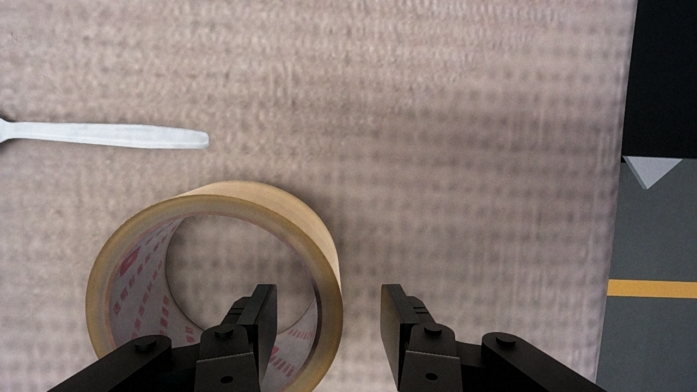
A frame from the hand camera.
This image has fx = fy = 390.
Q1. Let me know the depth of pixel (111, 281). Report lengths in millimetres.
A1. It's about 139 millimetres away.

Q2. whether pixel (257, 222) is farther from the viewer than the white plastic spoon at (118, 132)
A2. no

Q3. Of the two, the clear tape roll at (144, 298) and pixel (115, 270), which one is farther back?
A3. Farther: the clear tape roll at (144, 298)

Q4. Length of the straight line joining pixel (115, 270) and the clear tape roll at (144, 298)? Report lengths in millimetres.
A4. They're about 34 millimetres apart.

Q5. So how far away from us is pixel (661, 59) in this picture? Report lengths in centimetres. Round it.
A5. Roughly 31 centimetres.

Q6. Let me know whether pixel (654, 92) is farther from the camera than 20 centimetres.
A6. yes

